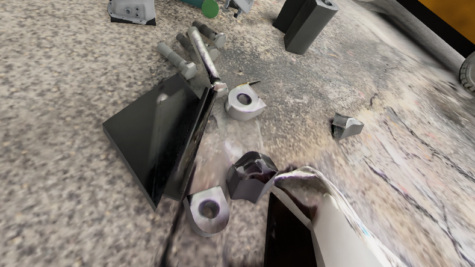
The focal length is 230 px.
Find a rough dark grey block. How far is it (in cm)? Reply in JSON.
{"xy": [250, 175], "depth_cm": 73.4}
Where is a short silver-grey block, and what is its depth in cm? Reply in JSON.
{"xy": [217, 195], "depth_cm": 69.9}
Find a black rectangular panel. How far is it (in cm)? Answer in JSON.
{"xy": [150, 147], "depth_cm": 69.6}
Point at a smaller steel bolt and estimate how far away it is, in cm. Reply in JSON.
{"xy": [219, 40], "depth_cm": 111.6}
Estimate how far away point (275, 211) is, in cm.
75.9
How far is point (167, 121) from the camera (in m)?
0.764
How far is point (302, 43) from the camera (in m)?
1.302
